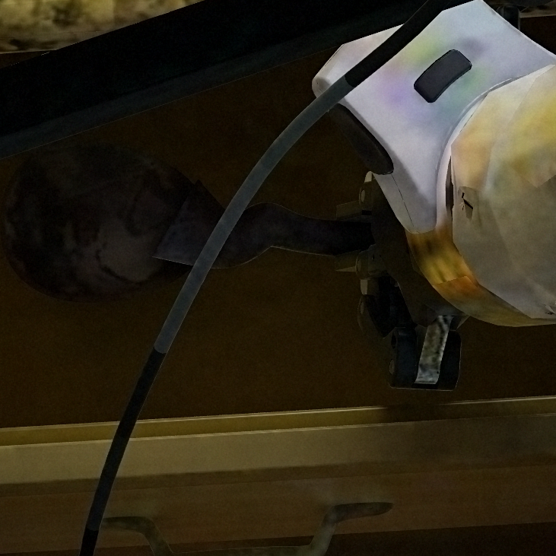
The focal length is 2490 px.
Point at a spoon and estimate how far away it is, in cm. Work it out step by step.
Pixel: (118, 239)
Edge pixels: (9, 180), (188, 270)
Apparent span = sqrt((188 - 9)^2 + (270 - 180)^2) = 200 px
Actual span: about 8.8 cm
Depth = focal length * actual span / apparent span = 2490 * 8.8 / 200 = 109.6 cm
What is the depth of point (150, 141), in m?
1.155
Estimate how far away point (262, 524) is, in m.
1.084
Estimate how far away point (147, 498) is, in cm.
100.9
